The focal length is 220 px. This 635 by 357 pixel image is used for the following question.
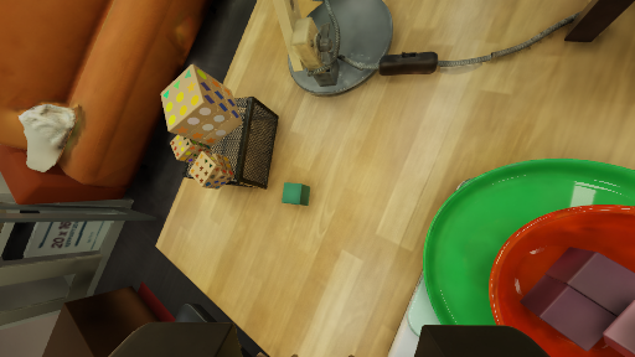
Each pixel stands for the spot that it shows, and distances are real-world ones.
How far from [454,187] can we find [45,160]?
1.977 metres

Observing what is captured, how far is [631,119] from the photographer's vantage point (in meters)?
0.175

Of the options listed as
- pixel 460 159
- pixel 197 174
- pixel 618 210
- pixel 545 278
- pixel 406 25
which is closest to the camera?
pixel 618 210

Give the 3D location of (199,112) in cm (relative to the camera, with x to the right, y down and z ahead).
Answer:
(-12.3, -6.9, 22.3)

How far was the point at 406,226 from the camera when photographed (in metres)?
0.229

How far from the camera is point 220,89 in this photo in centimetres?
25.5

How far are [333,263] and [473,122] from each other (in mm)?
214

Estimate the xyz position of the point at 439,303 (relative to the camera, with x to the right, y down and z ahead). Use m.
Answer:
(0.101, 0.103, 0.178)

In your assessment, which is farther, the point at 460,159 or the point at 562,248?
the point at 460,159

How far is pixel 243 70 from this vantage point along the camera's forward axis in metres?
0.368

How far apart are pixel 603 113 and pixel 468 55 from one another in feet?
0.400

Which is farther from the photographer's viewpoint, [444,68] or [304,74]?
[304,74]

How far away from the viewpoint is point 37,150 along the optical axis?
48.47 inches

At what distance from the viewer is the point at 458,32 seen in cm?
23.9

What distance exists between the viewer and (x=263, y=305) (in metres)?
0.282

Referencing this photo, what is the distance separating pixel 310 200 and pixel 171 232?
27.2 cm

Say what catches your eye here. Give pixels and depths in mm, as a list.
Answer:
- lamp power cord (520, 46): 208 mm
- crumpled white cloth (46, 139): 1235 mm
- purple cube (582, 322): 126 mm
- green cube (292, 190): 263 mm
- small dark wooden stand (608, 11): 166 mm
- black mesh basket (251, 145): 273 mm

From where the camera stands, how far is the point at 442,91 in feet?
0.775
